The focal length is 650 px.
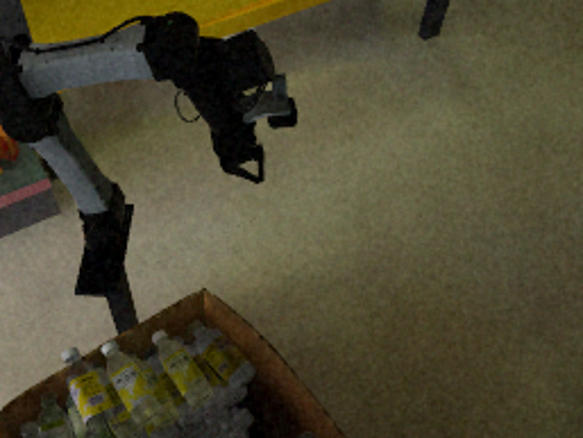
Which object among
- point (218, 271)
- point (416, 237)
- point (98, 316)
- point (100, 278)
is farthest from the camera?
point (416, 237)

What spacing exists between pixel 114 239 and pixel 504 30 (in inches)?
77.77

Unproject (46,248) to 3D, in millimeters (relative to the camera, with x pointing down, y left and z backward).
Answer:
(87, 723, -1862)

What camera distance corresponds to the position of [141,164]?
2.081m

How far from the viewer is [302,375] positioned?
169.5 cm

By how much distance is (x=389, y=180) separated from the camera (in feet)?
6.947

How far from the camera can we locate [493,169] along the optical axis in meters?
2.178

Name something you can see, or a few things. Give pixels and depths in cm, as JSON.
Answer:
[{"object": "lemon soda bottle", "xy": [141, 396], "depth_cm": 114.2}]

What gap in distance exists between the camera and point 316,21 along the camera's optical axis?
2.576m

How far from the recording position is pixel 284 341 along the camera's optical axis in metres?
1.749

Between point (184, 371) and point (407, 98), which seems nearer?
point (184, 371)

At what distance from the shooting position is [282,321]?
5.857 feet

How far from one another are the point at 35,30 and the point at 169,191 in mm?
624

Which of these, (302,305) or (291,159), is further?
(291,159)

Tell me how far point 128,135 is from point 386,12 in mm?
1163

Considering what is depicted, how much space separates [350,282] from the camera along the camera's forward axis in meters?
1.877

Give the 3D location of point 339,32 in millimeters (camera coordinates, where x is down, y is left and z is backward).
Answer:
(-710, -177, -2543)

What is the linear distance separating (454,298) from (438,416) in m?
0.356
